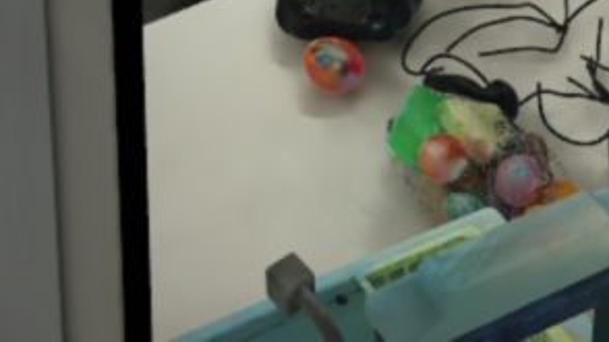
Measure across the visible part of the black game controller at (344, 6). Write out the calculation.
True size ~ 14.9 cm
Opposite edges: (275, 3), (418, 10)
Size in the image = sqrt((418 - 275)**2 + (10 - 3)**2) = 143 px
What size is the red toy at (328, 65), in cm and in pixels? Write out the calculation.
True size ~ 6.0 cm
Opposite edges: (305, 65), (364, 65)
Size in the image = 364 - 305 = 59 px
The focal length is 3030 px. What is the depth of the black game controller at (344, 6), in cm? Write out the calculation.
Distance from the camera = focal length * true size / size in the image = 3030 * 14.9 / 143 = 315.7 cm
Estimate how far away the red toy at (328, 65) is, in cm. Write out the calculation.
Distance from the camera = focal length * true size / size in the image = 3030 * 6.0 / 59 = 308.1 cm
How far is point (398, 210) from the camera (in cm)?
299.8
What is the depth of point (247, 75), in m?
3.142
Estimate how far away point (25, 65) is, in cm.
215.4
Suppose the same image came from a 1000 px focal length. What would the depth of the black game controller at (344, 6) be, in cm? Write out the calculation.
Distance from the camera = focal length * true size / size in the image = 1000 * 14.9 / 143 = 104.2 cm
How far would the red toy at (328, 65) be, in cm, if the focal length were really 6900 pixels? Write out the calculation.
Distance from the camera = focal length * true size / size in the image = 6900 * 6.0 / 59 = 701.7 cm
